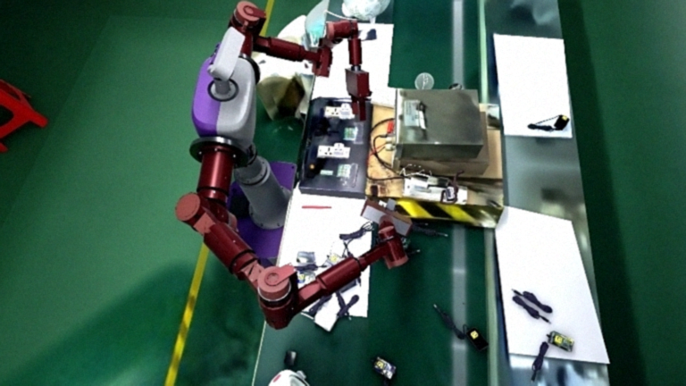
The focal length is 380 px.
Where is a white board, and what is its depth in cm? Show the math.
Position in the image: (555, 261)
Opposite edges: (542, 214), (559, 358)
Span in the image = sqrt((559 - 542)^2 + (358 - 214)^2) = 145 px
Physical span: about 49.1 cm
Distance from the camera = focal length * physical span / span in the image = 380 * 49.1 / 145 = 128.7 cm
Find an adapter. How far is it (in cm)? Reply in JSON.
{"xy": [478, 338], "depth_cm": 121.9}
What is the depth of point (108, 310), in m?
2.13
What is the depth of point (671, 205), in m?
2.22
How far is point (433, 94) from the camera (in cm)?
129.6
